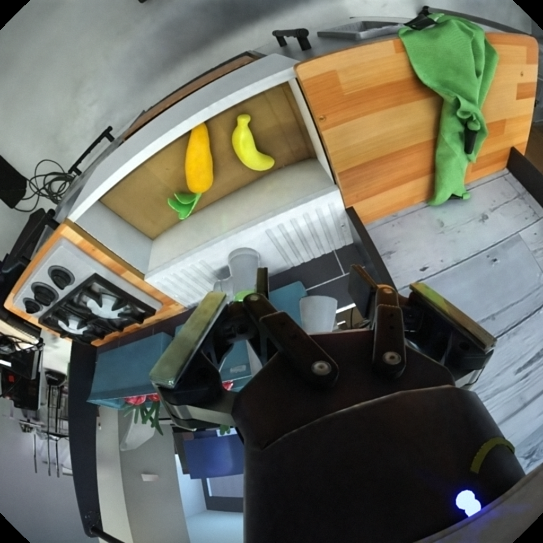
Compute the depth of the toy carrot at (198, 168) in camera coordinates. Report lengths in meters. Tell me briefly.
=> About 0.291 m from the camera.
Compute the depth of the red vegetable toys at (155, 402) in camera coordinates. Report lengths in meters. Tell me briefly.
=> About 0.376 m from the camera.
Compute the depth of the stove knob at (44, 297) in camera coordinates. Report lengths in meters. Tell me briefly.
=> About 0.304 m from the camera.
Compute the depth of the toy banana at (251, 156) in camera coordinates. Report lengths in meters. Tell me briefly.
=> About 0.301 m from the camera.
